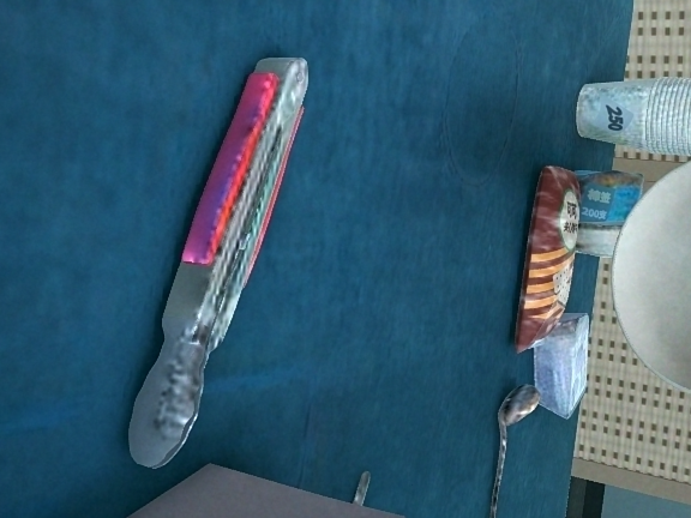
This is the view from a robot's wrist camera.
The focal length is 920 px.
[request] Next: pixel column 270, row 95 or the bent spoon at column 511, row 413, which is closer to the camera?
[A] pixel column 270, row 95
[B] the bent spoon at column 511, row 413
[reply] A
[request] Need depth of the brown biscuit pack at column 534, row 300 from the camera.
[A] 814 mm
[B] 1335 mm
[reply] A
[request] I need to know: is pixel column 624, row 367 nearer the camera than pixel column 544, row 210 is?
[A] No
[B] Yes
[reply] A
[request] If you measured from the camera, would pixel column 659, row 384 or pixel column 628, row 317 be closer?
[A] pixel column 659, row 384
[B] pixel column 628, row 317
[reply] B
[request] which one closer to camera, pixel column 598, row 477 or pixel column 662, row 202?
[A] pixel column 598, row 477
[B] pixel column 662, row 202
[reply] B
